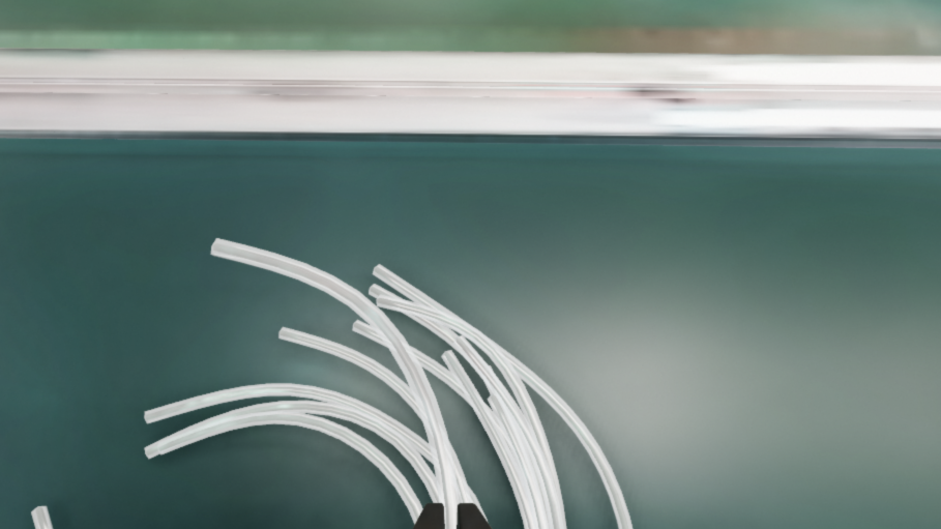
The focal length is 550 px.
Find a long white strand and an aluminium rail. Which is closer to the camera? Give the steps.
Long white strand: at (406, 360), depth: about 13.8 cm
Aluminium rail: at (811, 110), depth: about 22.9 cm
Compare the depths: 13.8 < 22.9
Answer: long white strand
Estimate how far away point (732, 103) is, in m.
0.230
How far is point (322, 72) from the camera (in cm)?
23.6
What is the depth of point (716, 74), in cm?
23.3
